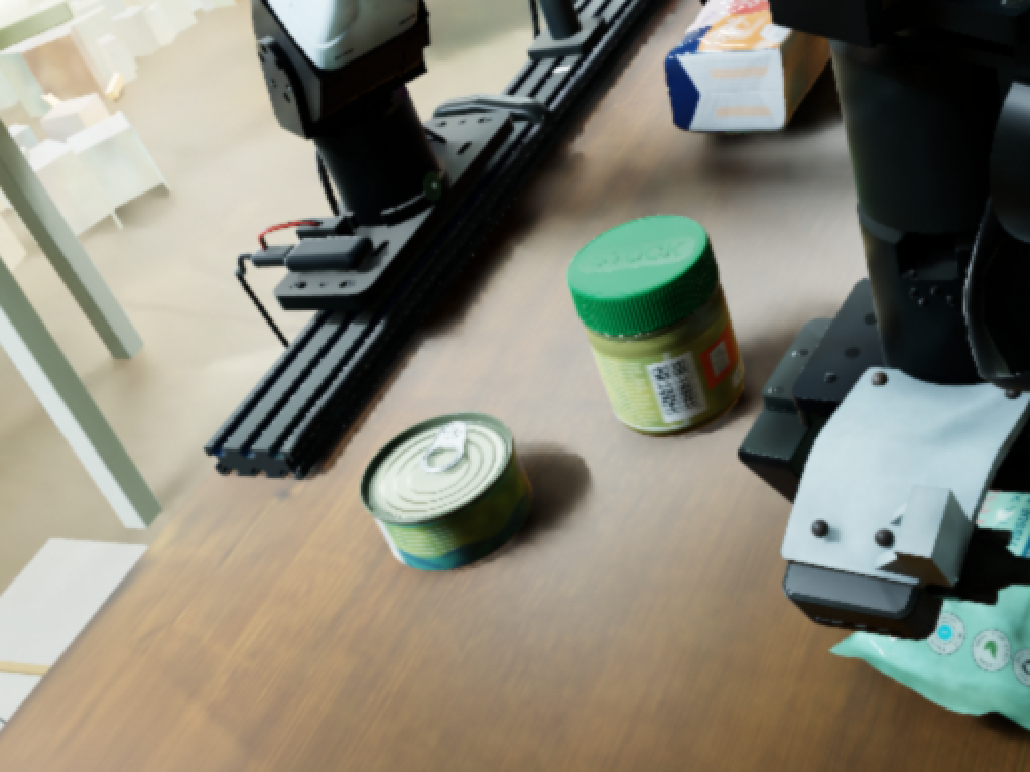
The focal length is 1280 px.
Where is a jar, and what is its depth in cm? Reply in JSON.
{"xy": [668, 388], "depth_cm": 58.5}
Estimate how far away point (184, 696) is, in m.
0.582
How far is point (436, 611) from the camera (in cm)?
57.2
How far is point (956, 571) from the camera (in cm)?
34.9
